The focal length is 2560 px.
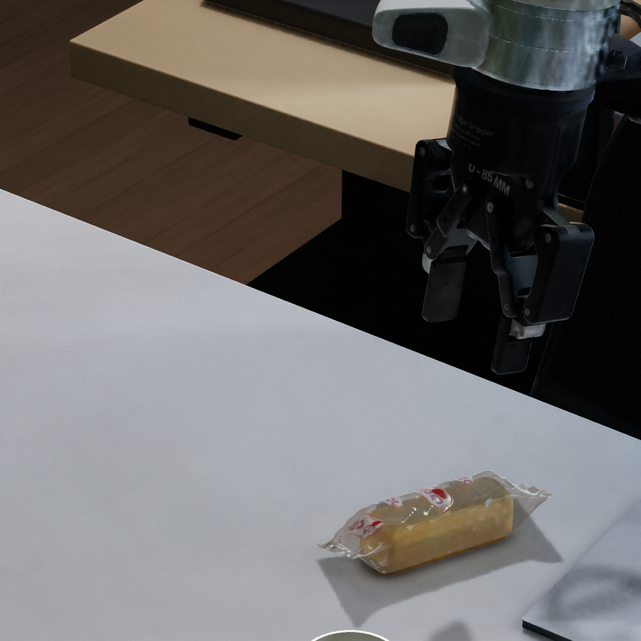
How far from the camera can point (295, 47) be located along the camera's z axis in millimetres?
2091

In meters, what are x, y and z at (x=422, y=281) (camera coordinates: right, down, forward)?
(0.090, -0.035, 2.258)

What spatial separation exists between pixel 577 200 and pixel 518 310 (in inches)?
17.13

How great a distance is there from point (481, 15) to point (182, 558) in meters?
0.395

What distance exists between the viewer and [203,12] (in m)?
2.147

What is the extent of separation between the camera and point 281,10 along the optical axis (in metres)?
2.115

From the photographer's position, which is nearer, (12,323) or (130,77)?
(12,323)

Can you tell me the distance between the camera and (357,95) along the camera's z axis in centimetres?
201.8

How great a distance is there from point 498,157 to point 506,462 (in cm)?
29.4

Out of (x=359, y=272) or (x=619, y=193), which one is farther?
(x=359, y=272)

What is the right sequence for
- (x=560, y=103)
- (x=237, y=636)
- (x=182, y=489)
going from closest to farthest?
(x=560, y=103), (x=237, y=636), (x=182, y=489)

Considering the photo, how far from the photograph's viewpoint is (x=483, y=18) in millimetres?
1380

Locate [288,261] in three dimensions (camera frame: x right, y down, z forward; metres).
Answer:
(-0.028, -0.053, 2.287)

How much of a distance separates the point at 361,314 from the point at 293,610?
0.721m

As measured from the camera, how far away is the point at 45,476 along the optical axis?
1630mm

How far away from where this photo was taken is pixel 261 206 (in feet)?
11.370

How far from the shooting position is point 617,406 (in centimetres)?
169.1
